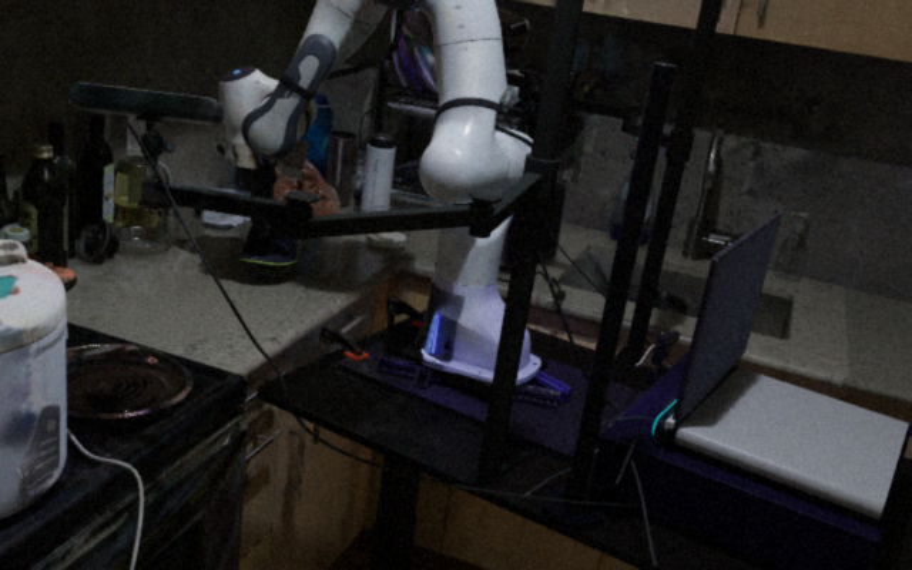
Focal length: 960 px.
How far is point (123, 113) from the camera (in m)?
1.132
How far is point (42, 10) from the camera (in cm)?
181.4
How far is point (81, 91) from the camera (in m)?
1.113
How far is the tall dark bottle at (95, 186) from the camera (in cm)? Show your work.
Real span ≈ 6.9 cm
Opposite edges: (78, 186), (113, 186)
Apparent span = 113 - 78 = 35 px
Depth = focal length × real span / apparent span = 960 × 6.9 / 35 = 189.3 cm
